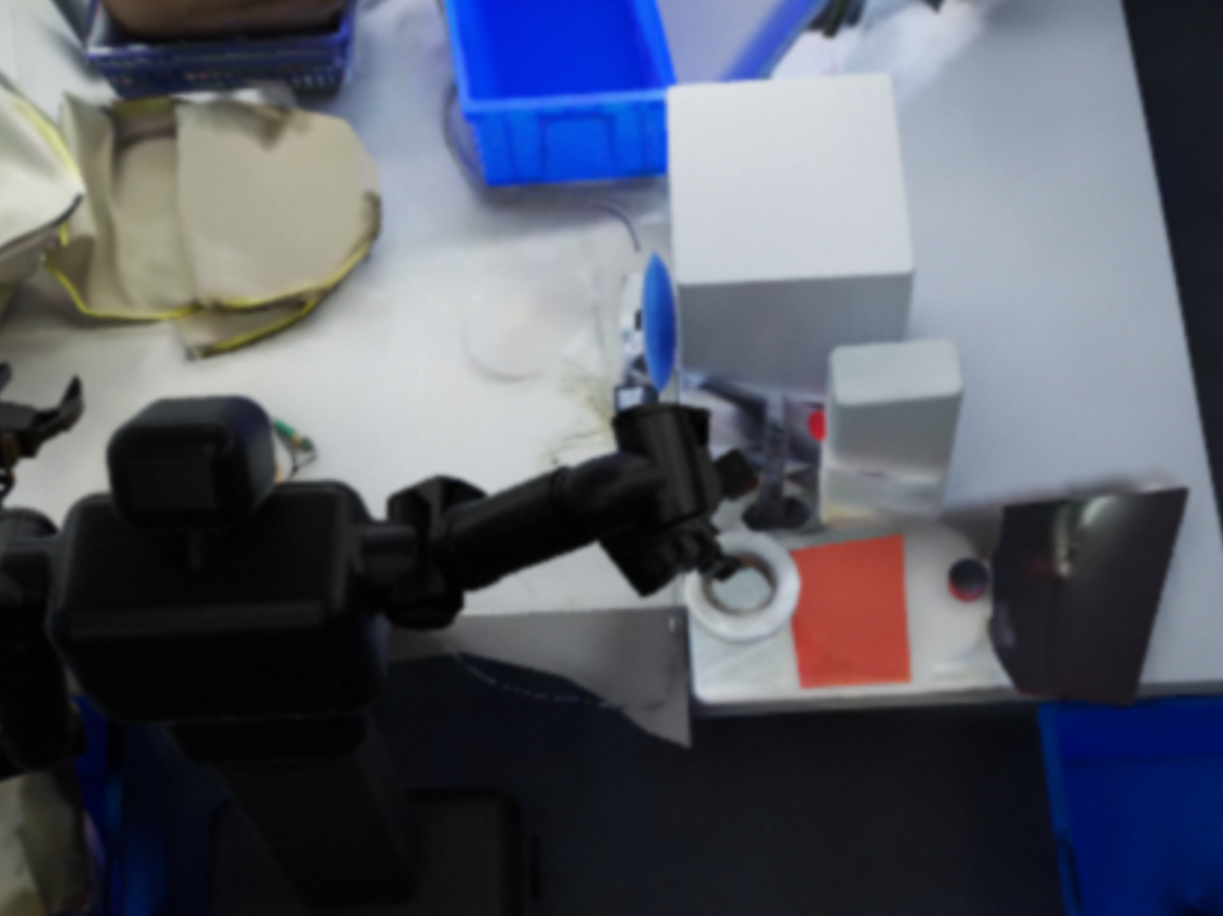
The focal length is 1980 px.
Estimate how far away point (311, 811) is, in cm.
249.4
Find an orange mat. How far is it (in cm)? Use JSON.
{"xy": [831, 627], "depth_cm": 253.1}
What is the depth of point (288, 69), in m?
3.010
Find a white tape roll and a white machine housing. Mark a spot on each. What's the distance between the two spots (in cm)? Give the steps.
White tape roll: pixel (722, 624), depth ≈ 244.2 cm
White machine housing: pixel (813, 193), depth ≈ 229.5 cm
Offset in the image plane ≈ 52.2 cm
Depth offset = 244.2 − 229.5 = 14.7 cm
Distance = √(offset in the image plane² + depth offset²) = √(52.2² + 14.7²) = 54.2 cm
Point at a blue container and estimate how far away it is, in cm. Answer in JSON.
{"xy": [1153, 840], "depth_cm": 304.5}
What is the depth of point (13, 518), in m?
2.161
